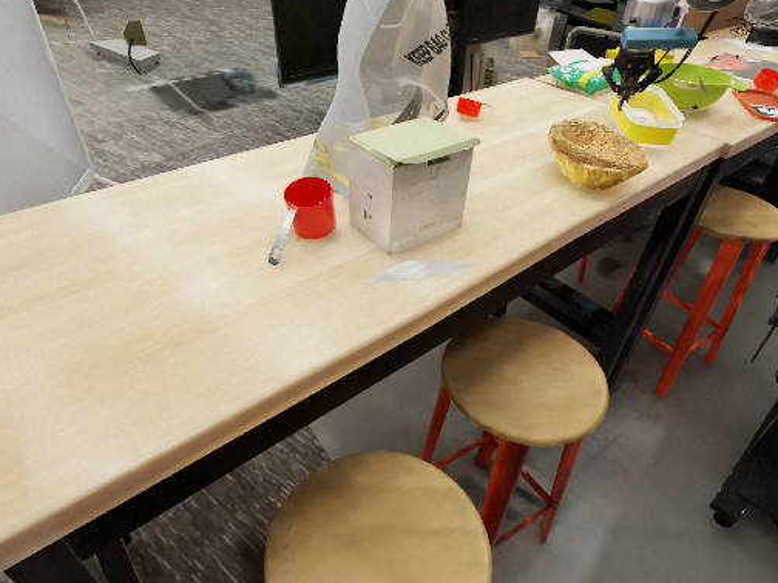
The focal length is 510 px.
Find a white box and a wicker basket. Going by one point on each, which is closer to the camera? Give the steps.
White box: pixel (409, 201), depth ≈ 75.0 cm
Wicker basket: pixel (573, 168), depth ≈ 95.5 cm
Compare the depths: 75.0 < 95.5
Answer: white box
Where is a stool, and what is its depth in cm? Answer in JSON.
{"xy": [343, 535], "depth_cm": 77.6}
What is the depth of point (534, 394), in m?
1.005
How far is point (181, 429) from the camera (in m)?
0.532
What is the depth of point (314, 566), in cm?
74.0
